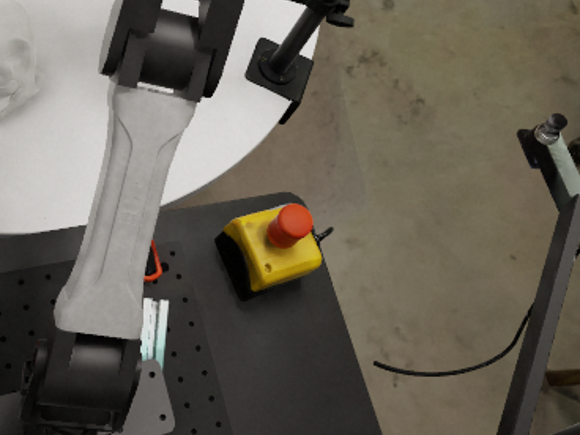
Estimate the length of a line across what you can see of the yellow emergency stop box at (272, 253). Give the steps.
Real size ≈ 8.1 cm
Edge pixels: (256, 212), (284, 284)
Size in the image = sqrt((284 - 256)^2 + (284 - 212)^2) = 77 px
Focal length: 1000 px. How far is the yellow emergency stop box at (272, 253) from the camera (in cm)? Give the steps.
Distance from the camera = focal length * real size / size in the image = 1000 * 8.1 / 77 = 105.2 cm
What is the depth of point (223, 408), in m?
0.98
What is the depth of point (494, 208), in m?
2.35
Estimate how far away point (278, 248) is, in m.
1.04
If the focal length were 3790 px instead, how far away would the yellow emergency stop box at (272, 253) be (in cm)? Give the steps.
Distance from the camera = focal length * real size / size in the image = 3790 * 8.1 / 77 = 398.7 cm
